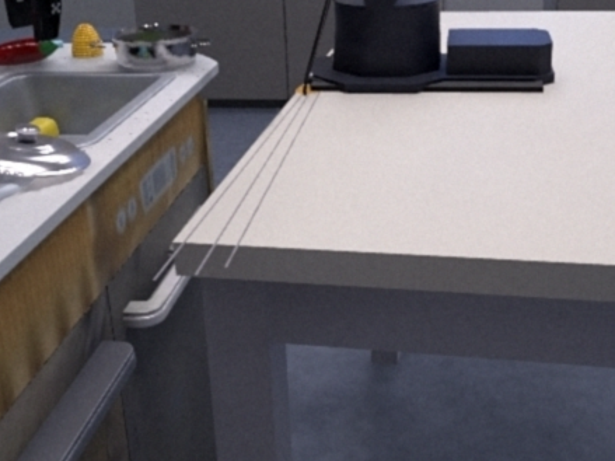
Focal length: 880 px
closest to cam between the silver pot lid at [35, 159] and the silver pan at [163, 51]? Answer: The silver pot lid.
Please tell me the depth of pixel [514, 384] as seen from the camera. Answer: Around 128.8 centimetres.
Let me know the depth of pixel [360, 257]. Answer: Around 49.4 centimetres.
